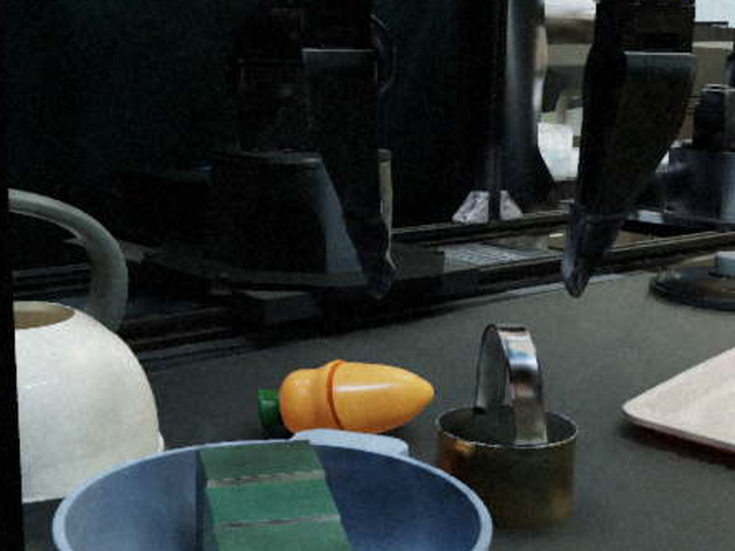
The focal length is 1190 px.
<question>So which is further, the round container seen at (485, 447) or the orange toy vegetable seen at (313, 391)?</question>
<answer>the orange toy vegetable</answer>
<question>The spot at pixel (614, 235) or the spot at pixel (461, 318), farther from camera?</question>
<answer>the spot at pixel (461, 318)</answer>
<question>For this image, determine the depth of the green segmented block seen at (275, 500). Use cm. No need to be exact.</question>
<answer>34 cm</answer>
